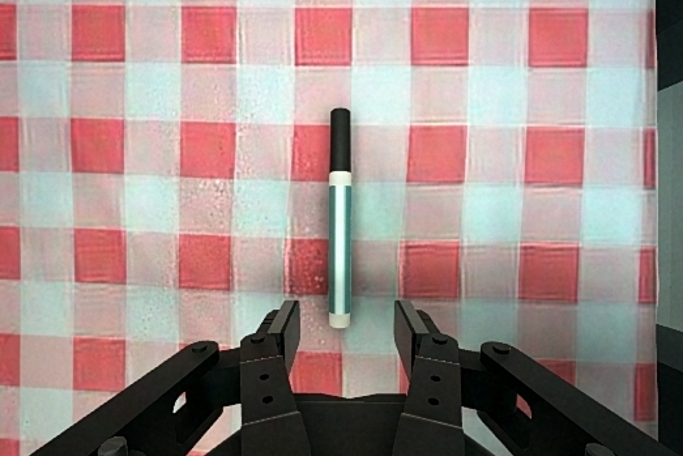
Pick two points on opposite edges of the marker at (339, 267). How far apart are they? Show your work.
Physical size ≈ 10.5 cm
Opposite edges: (339, 171), (339, 327)
Apparent size = 327 − 171 = 156 px
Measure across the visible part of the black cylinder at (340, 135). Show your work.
Physical size ≈ 4.2 cm
Opposite edges: (340, 107), (340, 170)
Apparent size = 170 − 107 = 63 px
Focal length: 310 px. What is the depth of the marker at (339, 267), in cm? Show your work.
Depth = focal length × physical size / apparent size = 310 × 10.5 / 156 = 20.9 cm
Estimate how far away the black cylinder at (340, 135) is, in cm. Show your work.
Depth = focal length × physical size / apparent size = 310 × 4.2 / 63 = 20.7 cm
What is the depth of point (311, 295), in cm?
22.4
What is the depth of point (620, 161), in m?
0.21
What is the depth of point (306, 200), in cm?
22.2
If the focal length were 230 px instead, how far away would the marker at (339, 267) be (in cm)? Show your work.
Depth = focal length × physical size / apparent size = 230 × 10.5 / 156 = 15.5 cm
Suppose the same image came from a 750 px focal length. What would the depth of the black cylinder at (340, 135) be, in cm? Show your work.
Depth = focal length × physical size / apparent size = 750 × 4.2 / 63 = 50.0 cm
